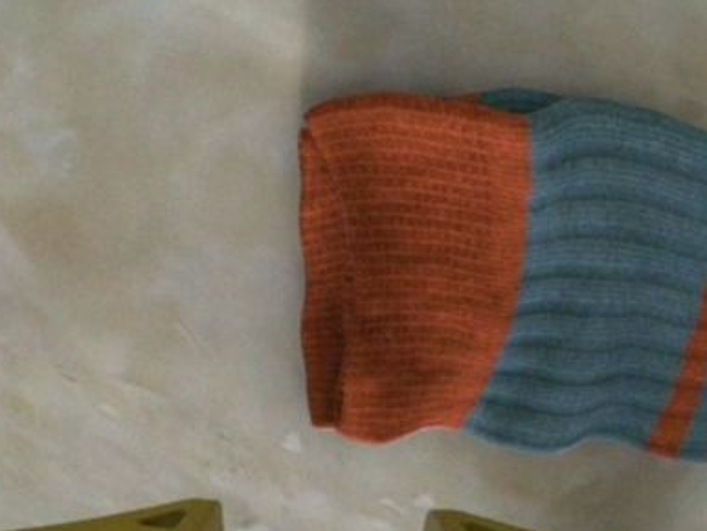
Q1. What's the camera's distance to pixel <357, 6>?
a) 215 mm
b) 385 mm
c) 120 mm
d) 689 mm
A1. c

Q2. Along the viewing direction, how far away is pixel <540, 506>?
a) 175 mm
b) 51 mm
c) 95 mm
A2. a

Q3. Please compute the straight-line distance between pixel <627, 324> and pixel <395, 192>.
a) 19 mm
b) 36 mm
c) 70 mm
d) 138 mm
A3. c

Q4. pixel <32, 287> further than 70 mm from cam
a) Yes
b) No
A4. a

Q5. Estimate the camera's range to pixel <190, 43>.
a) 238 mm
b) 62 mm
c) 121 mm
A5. c

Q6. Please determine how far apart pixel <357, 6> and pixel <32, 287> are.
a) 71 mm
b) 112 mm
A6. b

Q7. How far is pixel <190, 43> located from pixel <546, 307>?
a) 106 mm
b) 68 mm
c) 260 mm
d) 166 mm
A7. a

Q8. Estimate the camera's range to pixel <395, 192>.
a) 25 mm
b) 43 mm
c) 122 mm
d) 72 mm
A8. c

